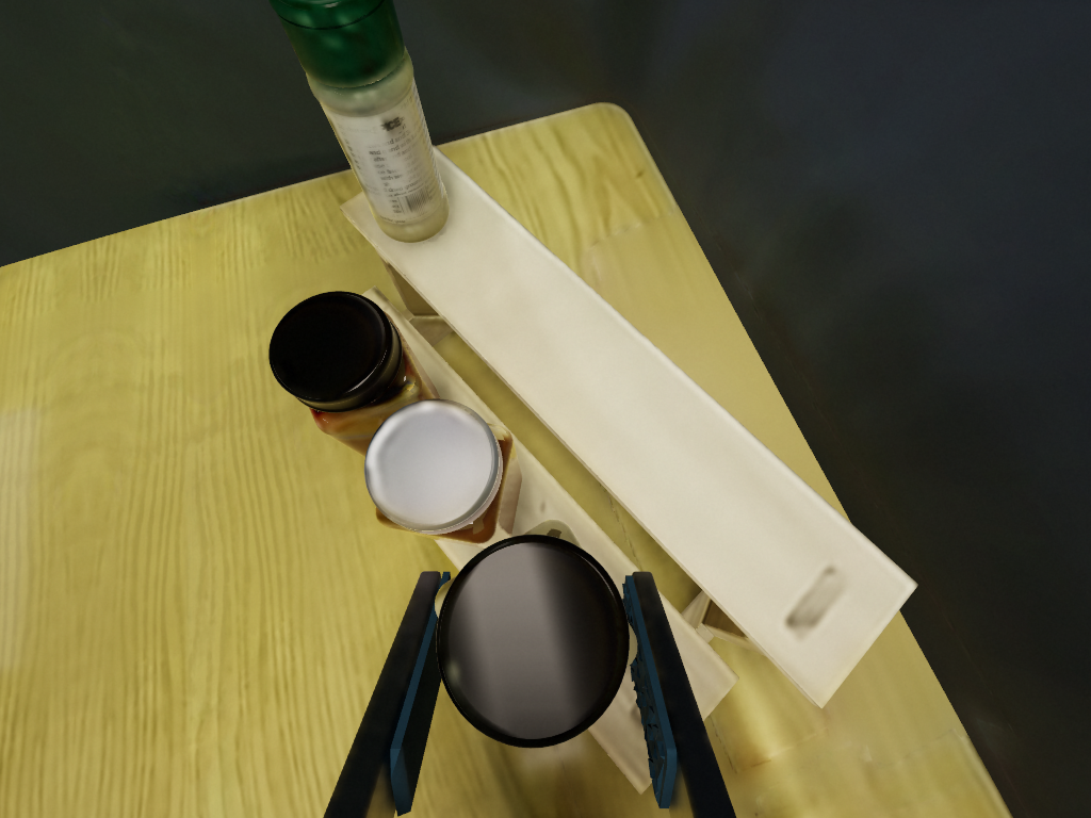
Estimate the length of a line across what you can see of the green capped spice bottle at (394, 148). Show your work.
Actual size ≈ 3.3 cm
Edges: (348, 161), (430, 139)
Apparent size = sqrt((430 - 348)^2 + (161 - 139)^2) = 85 px
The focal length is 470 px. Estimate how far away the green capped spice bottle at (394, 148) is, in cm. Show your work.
Depth = focal length * actual size / apparent size = 470 * 3.3 / 85 = 18.2 cm
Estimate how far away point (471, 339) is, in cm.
20.6
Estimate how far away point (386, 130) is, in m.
0.165
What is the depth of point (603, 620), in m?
0.102
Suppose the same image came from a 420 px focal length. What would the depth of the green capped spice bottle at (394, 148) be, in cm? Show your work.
Depth = focal length * actual size / apparent size = 420 * 3.3 / 85 = 16.3 cm
